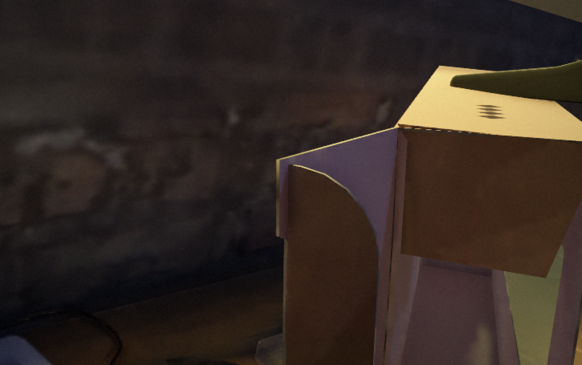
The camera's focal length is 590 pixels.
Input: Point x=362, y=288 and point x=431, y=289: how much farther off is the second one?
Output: ~18.9 cm
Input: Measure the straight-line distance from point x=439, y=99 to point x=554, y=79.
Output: ~3.1 cm
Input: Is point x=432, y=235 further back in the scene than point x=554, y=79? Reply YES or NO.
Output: NO
